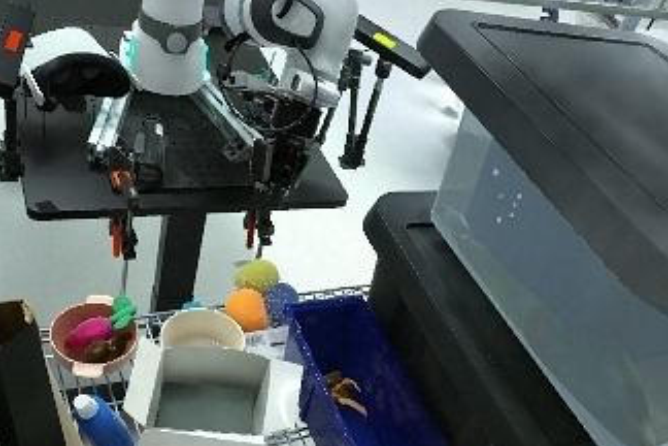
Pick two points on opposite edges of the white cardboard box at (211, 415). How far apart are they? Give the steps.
True size ≈ 20.4 cm
Opposite edges: (123, 405), (294, 426)
Size in pixels = √((294 − 123)² + (426 − 405)²) = 172 px
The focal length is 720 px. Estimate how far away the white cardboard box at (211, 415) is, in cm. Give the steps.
Depth = focal length × true size ÷ size in pixels = 720 × 20.4 ÷ 172 = 85.4 cm
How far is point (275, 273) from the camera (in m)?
1.235
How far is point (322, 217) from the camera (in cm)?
269.0
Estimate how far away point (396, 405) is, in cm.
104.6
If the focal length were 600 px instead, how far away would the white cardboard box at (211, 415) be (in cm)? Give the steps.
Depth = focal length × true size ÷ size in pixels = 600 × 20.4 ÷ 172 = 71.2 cm
